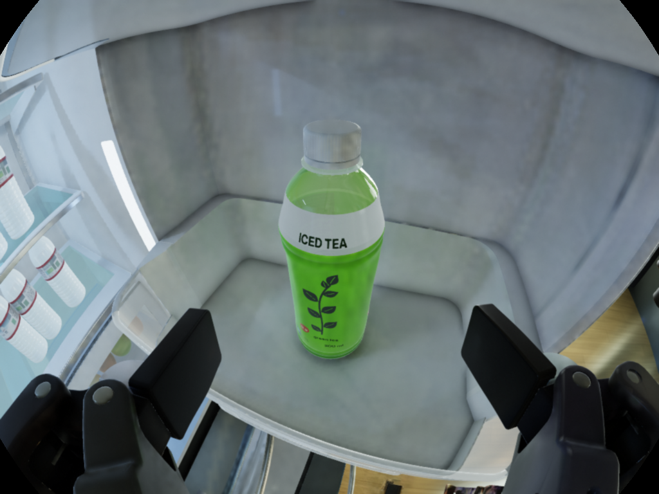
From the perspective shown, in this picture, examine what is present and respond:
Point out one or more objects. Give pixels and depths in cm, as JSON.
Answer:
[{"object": "white bottle", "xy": [44, 258], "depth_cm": 28.6}, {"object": "green bottle", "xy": [349, 214], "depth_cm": 12.8}]

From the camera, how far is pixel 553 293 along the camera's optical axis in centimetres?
14.0

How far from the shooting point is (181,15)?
10.8cm

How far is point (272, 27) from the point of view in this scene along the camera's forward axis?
15.2cm

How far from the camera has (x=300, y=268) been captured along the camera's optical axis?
15.2 centimetres

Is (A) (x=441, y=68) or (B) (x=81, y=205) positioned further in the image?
(B) (x=81, y=205)

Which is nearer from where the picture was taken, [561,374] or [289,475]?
[561,374]

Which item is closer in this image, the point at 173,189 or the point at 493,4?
the point at 493,4

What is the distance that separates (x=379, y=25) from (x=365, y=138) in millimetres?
93

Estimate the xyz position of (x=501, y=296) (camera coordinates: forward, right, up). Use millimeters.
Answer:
(190, 147, -43)

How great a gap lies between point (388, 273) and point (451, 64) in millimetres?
222

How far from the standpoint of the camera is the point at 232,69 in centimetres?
18.3

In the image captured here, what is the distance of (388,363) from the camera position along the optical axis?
236mm

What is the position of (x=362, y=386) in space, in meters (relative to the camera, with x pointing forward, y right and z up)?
(0.219, 0.031, -0.130)

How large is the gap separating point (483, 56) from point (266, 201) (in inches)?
9.53

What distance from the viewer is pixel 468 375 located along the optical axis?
214mm

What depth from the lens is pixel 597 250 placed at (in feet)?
0.324
